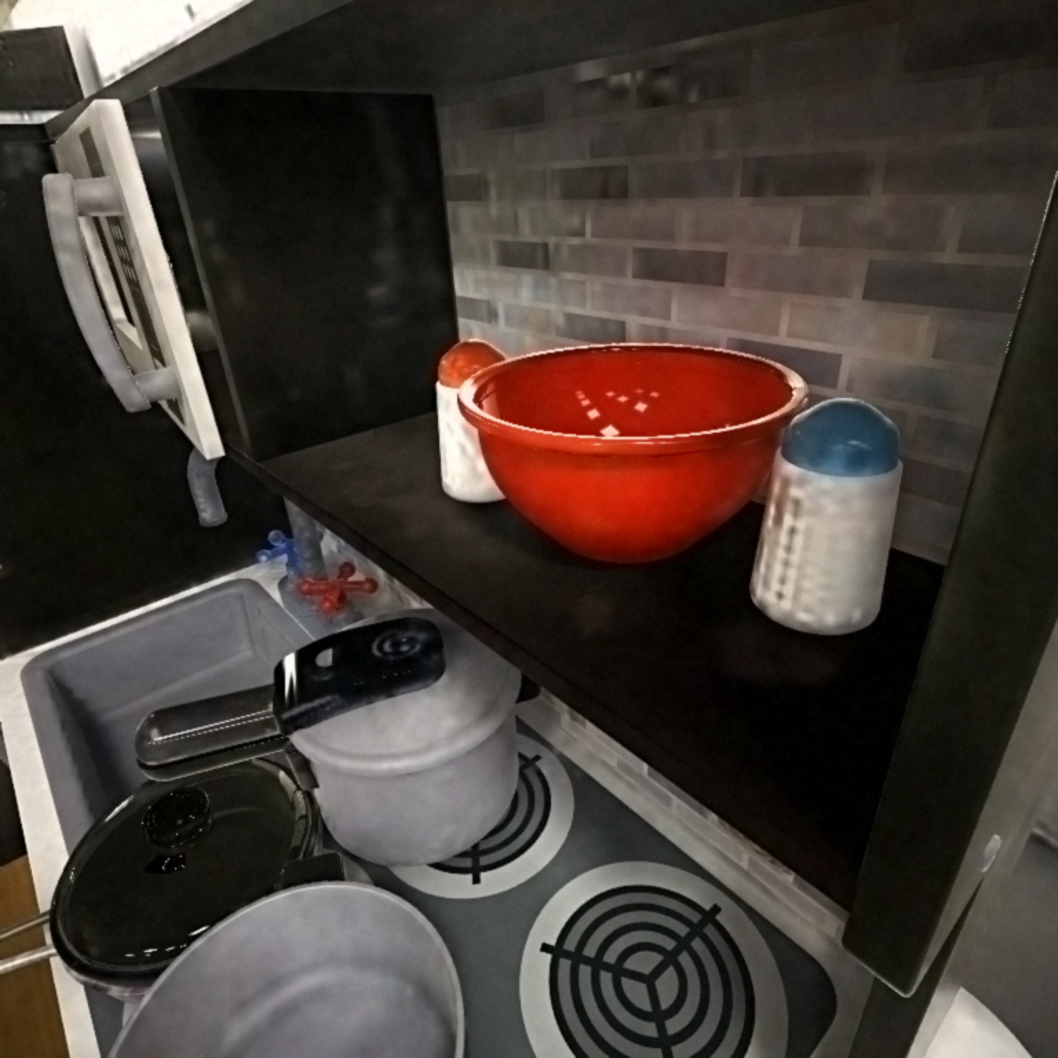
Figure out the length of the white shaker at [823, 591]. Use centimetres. 6.2 cm
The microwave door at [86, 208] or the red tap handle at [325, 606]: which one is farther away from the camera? The red tap handle
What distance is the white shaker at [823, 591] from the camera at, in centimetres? 17.4 cm
